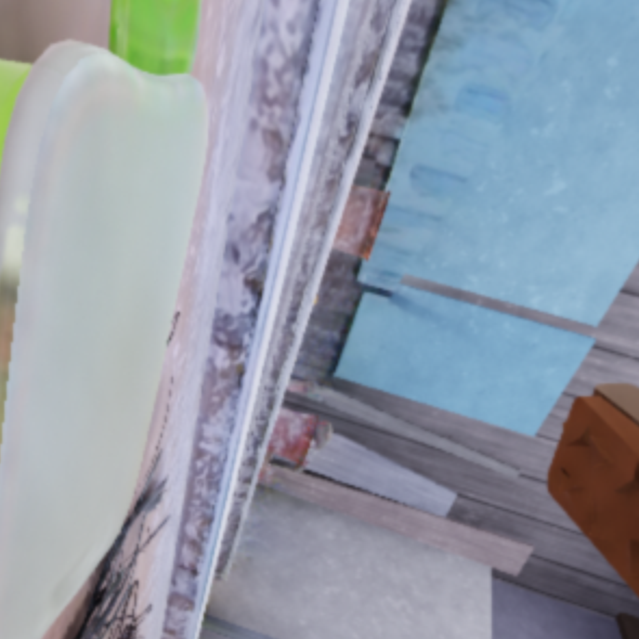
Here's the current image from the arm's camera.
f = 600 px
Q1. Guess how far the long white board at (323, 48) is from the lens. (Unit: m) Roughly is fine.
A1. about 0.48 m

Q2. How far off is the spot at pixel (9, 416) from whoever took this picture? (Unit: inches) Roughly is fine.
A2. about 5 in

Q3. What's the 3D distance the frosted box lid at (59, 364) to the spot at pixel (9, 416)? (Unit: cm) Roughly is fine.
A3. about 2 cm

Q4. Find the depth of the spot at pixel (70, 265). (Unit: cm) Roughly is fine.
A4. about 13 cm

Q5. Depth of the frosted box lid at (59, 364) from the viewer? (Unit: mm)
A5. about 131 mm

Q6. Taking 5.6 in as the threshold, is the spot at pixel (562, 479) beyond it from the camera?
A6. no

